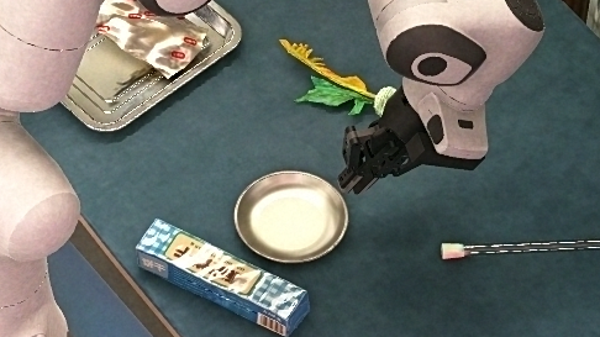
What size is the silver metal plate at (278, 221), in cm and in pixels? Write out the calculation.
Physical span ~ 13.5 cm
Edge pixels: (234, 216), (347, 216)
Span in pixels = 347 - 234 = 113 px
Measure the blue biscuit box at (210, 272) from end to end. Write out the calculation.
Physical span ~ 21.1 cm
Edge pixels: (142, 239), (303, 317)
Span in pixels = sqrt((303 - 142)**2 + (317 - 239)**2) = 179 px
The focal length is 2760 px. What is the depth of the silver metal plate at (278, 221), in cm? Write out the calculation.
Depth = focal length * physical span / span in pixels = 2760 * 13.5 / 113 = 329.7 cm
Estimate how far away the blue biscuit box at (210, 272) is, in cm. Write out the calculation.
Depth = focal length * physical span / span in pixels = 2760 * 21.1 / 179 = 325.3 cm
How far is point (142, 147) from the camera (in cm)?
336.9
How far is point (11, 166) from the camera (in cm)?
284.6
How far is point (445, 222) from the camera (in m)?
3.30
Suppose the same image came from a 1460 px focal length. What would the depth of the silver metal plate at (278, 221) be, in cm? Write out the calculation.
Depth = focal length * physical span / span in pixels = 1460 * 13.5 / 113 = 174.4 cm
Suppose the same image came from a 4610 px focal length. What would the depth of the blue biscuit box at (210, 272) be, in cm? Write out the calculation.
Depth = focal length * physical span / span in pixels = 4610 * 21.1 / 179 = 543.4 cm
